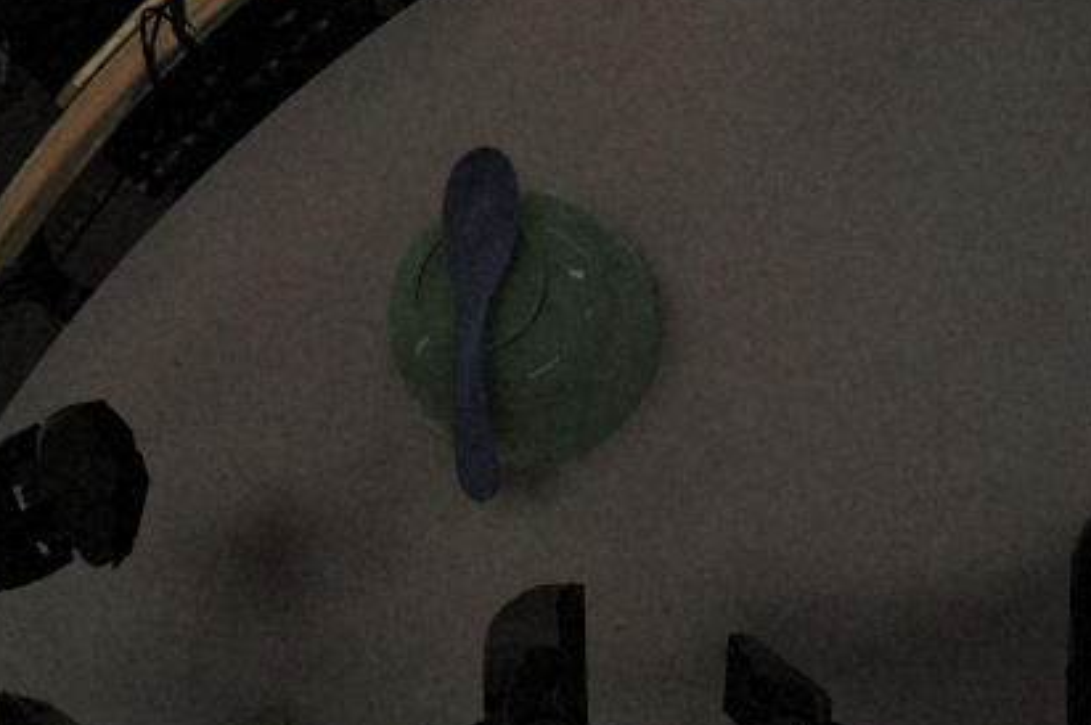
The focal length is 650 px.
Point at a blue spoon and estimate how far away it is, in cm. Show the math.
Pixel: (488, 247)
Edges: (480, 145), (480, 502)
Size in pixels = 502 - 145 = 357 px
True size: about 16.1 cm
Distance from the camera = focal length * true size / size in pixels = 650 * 16.1 / 357 = 29.3 cm
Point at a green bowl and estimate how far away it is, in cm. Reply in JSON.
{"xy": [554, 324], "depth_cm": 27.6}
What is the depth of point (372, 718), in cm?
30.2
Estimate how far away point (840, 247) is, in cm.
33.9
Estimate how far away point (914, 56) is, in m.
0.366
